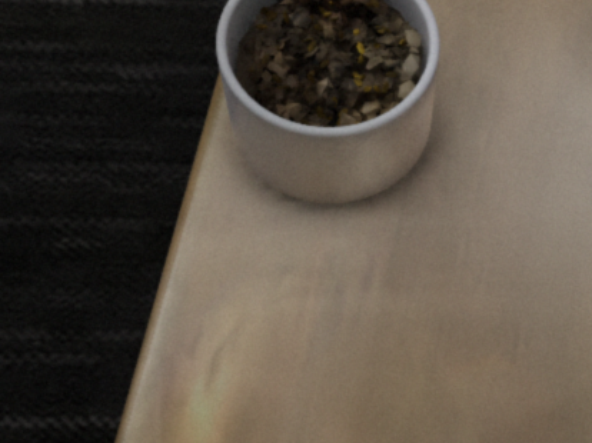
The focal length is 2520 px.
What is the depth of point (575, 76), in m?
0.984
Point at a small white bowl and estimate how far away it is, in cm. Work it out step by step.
Pixel: (358, 153)
Edges: (222, 77), (436, 77)
Size in the image = 436 - 222 = 214 px
Real size: about 7.7 cm
Distance from the camera = focal length * real size / size in the image = 2520 * 7.7 / 214 = 90.7 cm
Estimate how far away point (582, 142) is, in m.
0.967
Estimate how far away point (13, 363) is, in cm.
195.7
